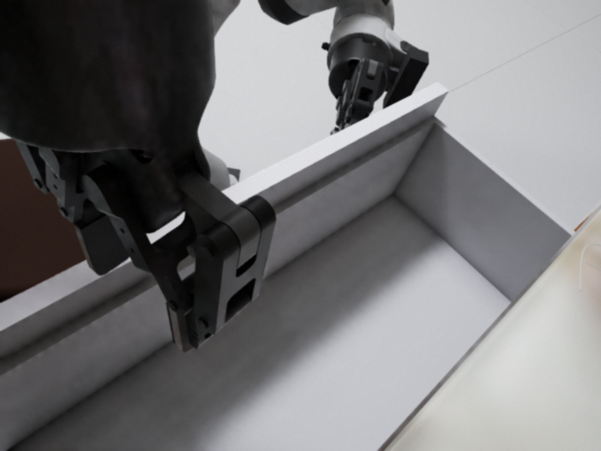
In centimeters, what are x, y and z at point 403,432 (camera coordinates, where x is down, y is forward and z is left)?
(11.9, 28.9, -5.9)

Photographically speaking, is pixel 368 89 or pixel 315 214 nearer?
pixel 315 214

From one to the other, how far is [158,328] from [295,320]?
14.8 centimetres

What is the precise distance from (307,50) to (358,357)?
33.79 inches

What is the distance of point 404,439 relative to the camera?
283mm

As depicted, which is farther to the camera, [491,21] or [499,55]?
[491,21]

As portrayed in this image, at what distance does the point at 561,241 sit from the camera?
1.715ft

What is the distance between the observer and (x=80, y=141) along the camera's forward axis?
0.138 meters

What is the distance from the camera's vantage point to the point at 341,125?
596mm

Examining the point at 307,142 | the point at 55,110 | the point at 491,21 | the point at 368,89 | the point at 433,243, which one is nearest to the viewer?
the point at 55,110

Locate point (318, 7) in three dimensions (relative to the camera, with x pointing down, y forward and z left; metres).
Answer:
(-0.295, 0.676, -0.025)

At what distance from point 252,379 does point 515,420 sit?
246 millimetres

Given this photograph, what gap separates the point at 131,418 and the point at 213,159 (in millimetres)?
428

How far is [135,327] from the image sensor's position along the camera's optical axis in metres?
0.398

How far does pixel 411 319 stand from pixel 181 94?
0.464 metres

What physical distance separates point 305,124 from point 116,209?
0.873 m

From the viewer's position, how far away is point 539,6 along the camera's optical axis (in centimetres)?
164.2

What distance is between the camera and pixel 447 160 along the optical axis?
0.581m

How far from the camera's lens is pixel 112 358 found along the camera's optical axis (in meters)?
0.409

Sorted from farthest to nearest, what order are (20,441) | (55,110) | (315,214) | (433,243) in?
(433,243), (315,214), (20,441), (55,110)

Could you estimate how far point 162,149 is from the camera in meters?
0.151

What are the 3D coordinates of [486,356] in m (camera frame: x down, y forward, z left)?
(0.086, 0.328, -0.122)

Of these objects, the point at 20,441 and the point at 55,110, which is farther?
the point at 20,441
